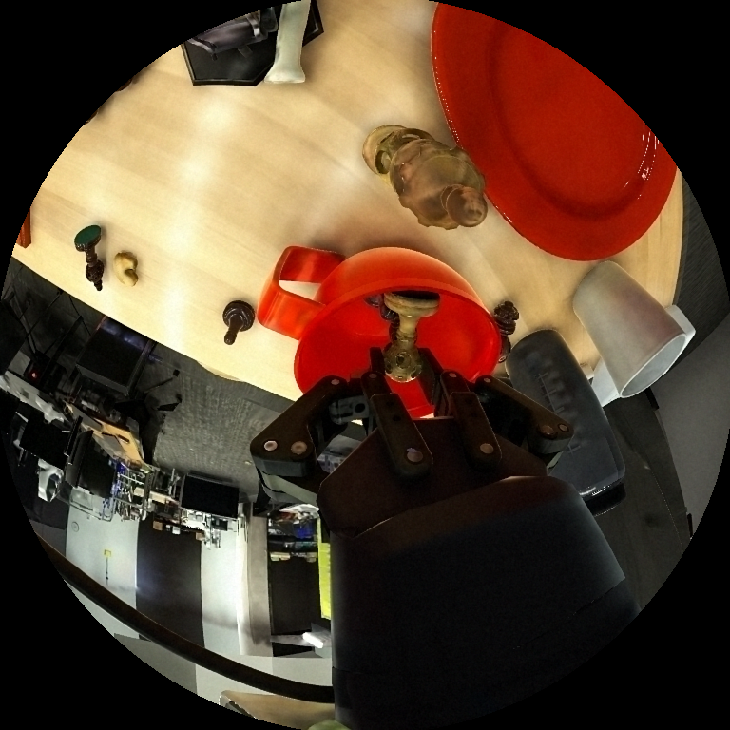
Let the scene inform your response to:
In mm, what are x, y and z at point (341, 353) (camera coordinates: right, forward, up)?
(-21, 232, 11)

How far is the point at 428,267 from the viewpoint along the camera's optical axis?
12.9 cm

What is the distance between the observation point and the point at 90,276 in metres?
0.124

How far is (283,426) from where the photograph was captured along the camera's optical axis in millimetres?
88

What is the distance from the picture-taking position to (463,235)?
0.167 metres

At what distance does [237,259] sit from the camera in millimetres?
170

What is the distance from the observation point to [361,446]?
0.086m

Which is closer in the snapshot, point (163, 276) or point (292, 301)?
point (292, 301)

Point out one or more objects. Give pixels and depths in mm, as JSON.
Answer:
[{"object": "light grey cup", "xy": [641, 359], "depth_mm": 121}, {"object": "dark brown pawn", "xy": [234, 312], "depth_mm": 197}]

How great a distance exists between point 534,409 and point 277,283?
137 millimetres

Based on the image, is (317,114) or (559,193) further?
(559,193)

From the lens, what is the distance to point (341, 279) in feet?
0.444

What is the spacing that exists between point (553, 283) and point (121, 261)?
0.406 meters

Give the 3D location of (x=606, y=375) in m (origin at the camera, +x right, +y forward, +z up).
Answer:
(0.402, 0.289, -0.018)

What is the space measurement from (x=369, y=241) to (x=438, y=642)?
19.9 cm

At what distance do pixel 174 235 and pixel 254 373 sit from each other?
0.180 metres

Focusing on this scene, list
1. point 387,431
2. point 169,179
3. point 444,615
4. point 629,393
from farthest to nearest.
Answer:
point 629,393 → point 169,179 → point 387,431 → point 444,615

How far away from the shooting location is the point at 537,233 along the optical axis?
5.39 inches
